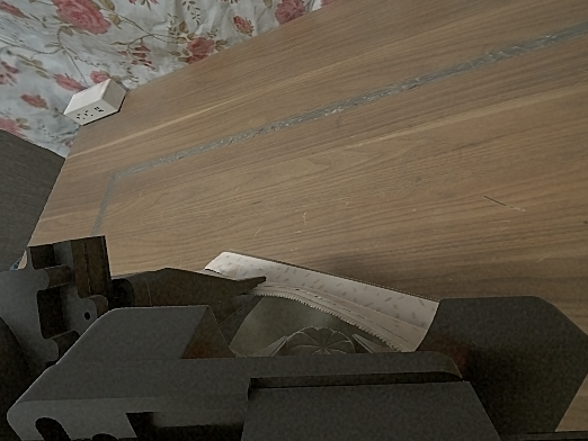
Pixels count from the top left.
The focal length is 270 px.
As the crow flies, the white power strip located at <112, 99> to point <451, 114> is 75.3 centimetres.
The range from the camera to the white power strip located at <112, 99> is 67.9 centimetres.
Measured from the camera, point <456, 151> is 30.2 centimetres away.
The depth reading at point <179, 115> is 57.7 centimetres.
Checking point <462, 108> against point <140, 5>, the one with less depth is point <462, 108>.
